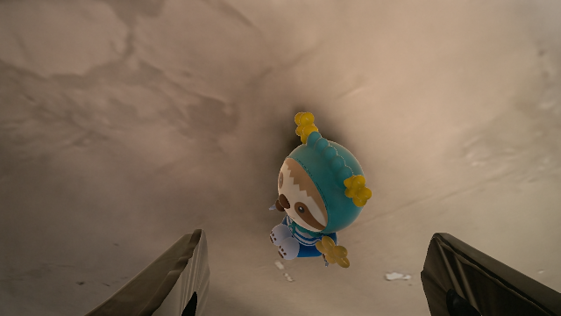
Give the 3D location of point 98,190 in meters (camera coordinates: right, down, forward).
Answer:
(-0.069, 0.012, 0.131)

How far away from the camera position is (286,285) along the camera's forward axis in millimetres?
159

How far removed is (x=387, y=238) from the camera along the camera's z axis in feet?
0.450

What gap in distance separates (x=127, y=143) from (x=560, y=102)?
0.136 meters

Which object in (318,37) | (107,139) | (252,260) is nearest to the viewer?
(318,37)

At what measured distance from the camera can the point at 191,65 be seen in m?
0.100

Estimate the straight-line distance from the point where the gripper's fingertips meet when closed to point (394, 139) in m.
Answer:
0.046

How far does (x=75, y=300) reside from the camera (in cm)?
17.8

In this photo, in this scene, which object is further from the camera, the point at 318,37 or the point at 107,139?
the point at 107,139

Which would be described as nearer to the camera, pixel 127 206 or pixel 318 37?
pixel 318 37

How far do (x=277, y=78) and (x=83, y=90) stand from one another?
61 millimetres

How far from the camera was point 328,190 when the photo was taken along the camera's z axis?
92 mm

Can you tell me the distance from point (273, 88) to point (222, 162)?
0.034 metres

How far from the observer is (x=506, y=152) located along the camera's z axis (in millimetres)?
111

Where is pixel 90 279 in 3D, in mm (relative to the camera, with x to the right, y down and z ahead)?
(-92, 59, 166)

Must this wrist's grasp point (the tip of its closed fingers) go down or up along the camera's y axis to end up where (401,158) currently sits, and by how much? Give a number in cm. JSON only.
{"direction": "up", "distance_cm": 2.5}

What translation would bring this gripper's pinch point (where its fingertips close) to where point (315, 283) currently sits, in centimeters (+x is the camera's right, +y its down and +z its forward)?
(0.5, 3.2, 6.8)

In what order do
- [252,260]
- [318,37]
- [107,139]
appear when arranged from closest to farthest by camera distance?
[318,37] → [107,139] → [252,260]

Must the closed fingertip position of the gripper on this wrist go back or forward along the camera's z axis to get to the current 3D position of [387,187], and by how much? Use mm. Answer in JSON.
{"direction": "forward", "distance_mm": 34}

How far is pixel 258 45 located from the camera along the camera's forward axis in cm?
9.6

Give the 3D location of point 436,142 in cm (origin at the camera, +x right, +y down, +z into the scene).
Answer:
(5.0, -0.5, 11.1)

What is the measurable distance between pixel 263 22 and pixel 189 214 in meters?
0.080

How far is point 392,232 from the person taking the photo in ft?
0.443

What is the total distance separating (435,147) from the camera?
0.112 metres

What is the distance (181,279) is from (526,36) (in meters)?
0.103

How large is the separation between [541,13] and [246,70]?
3.07 inches
